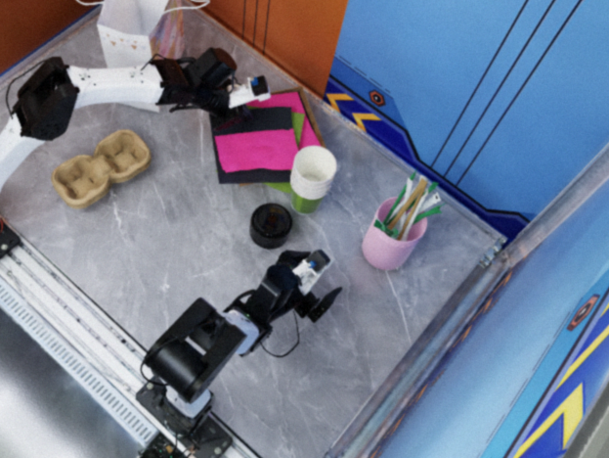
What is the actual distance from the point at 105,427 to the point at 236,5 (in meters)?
1.039

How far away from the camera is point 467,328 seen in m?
1.500

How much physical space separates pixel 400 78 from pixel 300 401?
0.711 metres

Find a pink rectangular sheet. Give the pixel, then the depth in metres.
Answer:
[260,150], 1.507 metres

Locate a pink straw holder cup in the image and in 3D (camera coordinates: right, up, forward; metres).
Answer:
(389, 251), at (0.176, -0.045, 1.410)

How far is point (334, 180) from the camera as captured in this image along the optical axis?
1583 millimetres

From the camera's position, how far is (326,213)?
1.542 meters

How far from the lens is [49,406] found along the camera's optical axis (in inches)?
50.75

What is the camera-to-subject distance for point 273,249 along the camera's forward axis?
1.488 meters

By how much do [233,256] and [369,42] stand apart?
1.796 ft

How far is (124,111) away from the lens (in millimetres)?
1594

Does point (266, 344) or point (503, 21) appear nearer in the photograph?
point (503, 21)

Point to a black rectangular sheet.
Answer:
(263,175)

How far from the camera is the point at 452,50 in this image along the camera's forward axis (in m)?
1.310

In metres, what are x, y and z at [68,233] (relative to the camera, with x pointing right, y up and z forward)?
(-0.511, -0.010, 1.447)

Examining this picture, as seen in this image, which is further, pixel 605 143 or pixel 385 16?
pixel 385 16

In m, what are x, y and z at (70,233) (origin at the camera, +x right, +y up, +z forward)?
(-0.507, -0.010, 1.448)

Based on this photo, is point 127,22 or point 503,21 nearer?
point 503,21

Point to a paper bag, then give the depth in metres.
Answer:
(152, 10), 1.596 metres

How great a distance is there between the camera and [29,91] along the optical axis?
1192mm

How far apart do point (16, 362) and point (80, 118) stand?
22.95 inches
